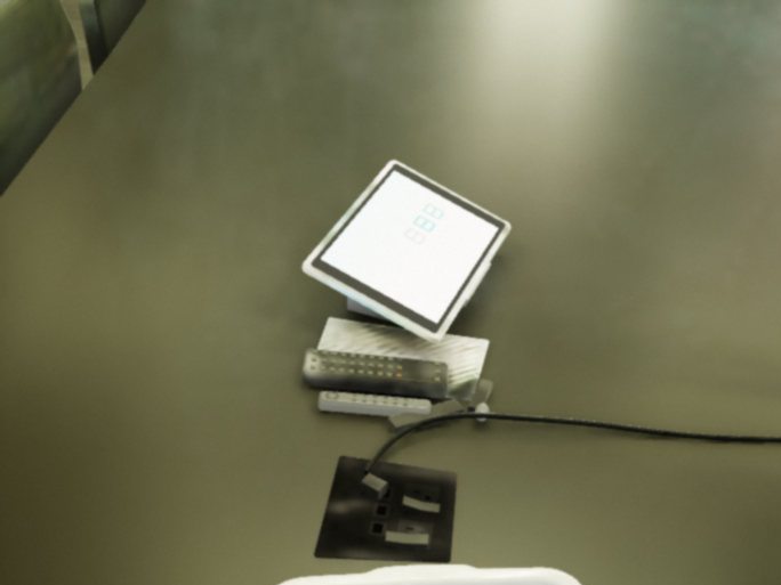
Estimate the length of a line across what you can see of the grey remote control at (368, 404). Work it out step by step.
True size ≈ 11.9 cm
Endpoints: (318, 400), (430, 409)
Apparent size = √((430 − 318)² + (409 − 400)²) = 112 px
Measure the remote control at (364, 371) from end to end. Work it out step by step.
True size ≈ 16.1 cm
Endpoints: (302, 366), (448, 380)
Apparent size = √((448 − 302)² + (380 − 366)²) = 147 px
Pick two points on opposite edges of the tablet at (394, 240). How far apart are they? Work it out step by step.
True size ≈ 17.5 cm
Endpoints: (344, 213), (474, 285)
Apparent size = √((474 − 344)² + (285 − 213)²) = 149 px
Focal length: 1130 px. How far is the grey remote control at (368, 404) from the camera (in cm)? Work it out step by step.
Distance from the camera = focal length × true size ÷ apparent size = 1130 × 11.9 ÷ 112 = 120.1 cm
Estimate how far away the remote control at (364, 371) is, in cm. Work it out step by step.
Distance from the camera = focal length × true size ÷ apparent size = 1130 × 16.1 ÷ 147 = 123.8 cm
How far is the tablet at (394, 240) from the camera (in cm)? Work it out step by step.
Distance from the camera = focal length × true size ÷ apparent size = 1130 × 17.5 ÷ 149 = 132.7 cm
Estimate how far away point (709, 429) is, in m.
1.237
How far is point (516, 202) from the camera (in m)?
1.543
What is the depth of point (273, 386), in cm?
123.7
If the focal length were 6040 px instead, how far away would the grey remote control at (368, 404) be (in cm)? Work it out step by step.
Distance from the camera = focal length × true size ÷ apparent size = 6040 × 11.9 ÷ 112 = 641.8 cm
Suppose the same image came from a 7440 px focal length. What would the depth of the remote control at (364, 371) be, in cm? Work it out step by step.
Distance from the camera = focal length × true size ÷ apparent size = 7440 × 16.1 ÷ 147 = 814.9 cm
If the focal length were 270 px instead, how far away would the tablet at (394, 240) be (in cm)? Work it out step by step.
Distance from the camera = focal length × true size ÷ apparent size = 270 × 17.5 ÷ 149 = 31.7 cm
